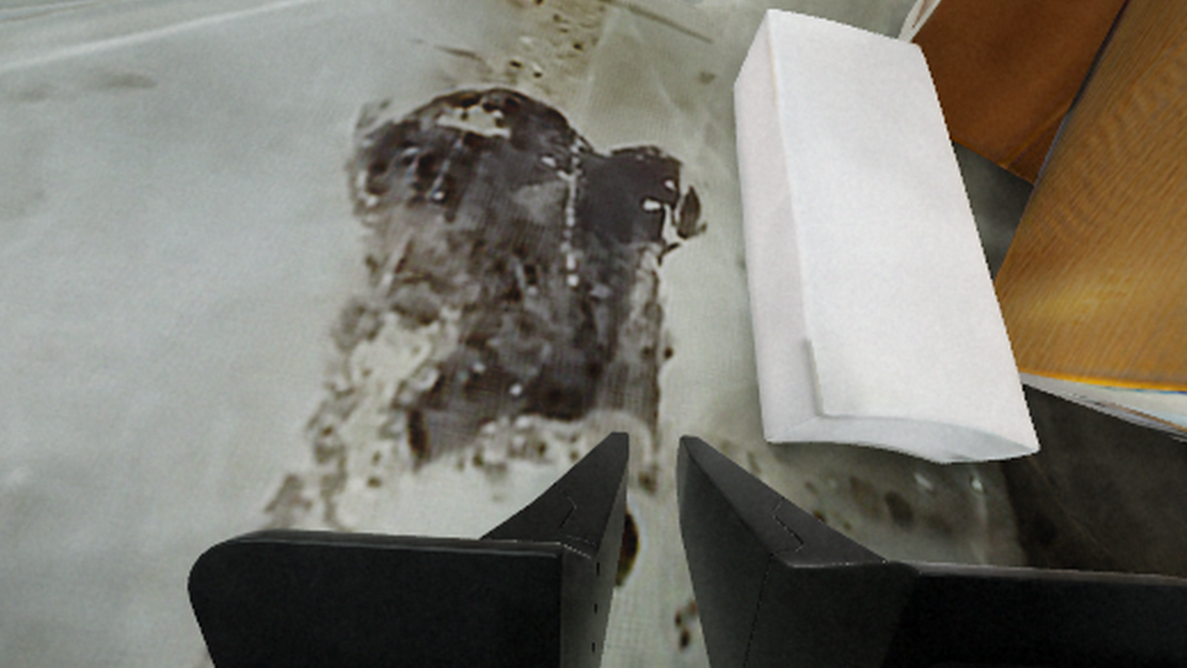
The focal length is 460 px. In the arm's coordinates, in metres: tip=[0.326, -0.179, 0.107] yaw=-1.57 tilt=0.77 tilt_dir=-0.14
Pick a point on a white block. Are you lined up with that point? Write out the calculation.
White block: at (865, 348)
Going straight down, the gripper lands at: (603, 499)
Gap right in the image ≈ 0.089 m
Gap up in the image ≈ 0.056 m
Image right, in the arm's axes = (cos(yaw), sin(yaw)) = (cos(-1.57), sin(-1.57)) = (0.001, -1.000)
Image up, in the arm's axes = (-sin(yaw), cos(yaw)) = (1.000, 0.001)
Move = gap right · image right + gap up · image up = 0.089 · (0.001, -1.000) + 0.056 · (1.000, 0.001) = (0.056, -0.089) m
New position = tip + move = (0.326, -0.179) + (0.056, -0.089) = (0.382, -0.268) m
Length of the move = √(0.056² + (-0.089)²) = 0.105 m
Lined up (within 0.02 m)? 0.105 ≥ 0.02, so no
